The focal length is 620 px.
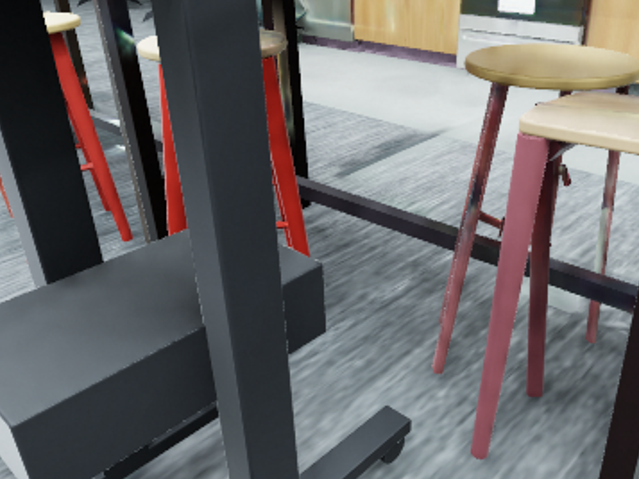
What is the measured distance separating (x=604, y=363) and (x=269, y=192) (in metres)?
0.984

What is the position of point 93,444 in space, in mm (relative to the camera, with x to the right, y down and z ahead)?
(-243, 222, 697)

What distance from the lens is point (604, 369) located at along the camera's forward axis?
4.288 ft

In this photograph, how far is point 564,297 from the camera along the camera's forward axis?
1.559 meters

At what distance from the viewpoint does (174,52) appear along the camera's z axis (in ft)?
1.942

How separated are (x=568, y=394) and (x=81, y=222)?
0.974 m

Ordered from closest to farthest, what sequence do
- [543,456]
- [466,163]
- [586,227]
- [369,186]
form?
1. [543,456]
2. [586,227]
3. [369,186]
4. [466,163]

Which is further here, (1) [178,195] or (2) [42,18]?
(1) [178,195]

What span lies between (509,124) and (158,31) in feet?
8.219

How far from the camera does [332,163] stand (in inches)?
97.87

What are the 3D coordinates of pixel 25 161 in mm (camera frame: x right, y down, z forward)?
(-354, -94, 790)

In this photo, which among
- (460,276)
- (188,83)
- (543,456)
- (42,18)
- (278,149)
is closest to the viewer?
(188,83)

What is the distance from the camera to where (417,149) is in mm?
2597

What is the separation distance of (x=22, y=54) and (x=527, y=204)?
0.663 m

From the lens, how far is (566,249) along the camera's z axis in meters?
1.781

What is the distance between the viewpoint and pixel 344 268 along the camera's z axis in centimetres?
174.5

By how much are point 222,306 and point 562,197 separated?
1706 millimetres

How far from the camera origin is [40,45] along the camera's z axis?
760mm

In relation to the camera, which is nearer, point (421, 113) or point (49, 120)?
point (49, 120)

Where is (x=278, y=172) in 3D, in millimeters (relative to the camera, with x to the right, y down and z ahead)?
(-90, -149, 1399)

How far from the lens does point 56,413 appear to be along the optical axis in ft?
2.142

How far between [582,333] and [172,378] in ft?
3.418

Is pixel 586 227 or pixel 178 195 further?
pixel 586 227
